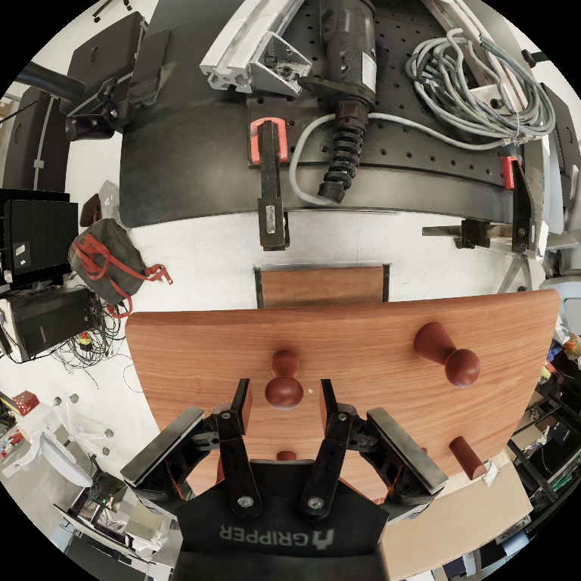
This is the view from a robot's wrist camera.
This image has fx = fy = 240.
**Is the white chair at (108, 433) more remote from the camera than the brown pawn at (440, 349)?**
yes

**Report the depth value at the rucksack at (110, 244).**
~78.8 cm

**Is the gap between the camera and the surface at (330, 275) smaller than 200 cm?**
yes

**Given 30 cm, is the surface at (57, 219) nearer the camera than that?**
no

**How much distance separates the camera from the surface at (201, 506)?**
~6.2 cm

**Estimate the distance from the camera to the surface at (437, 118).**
~15.7 cm

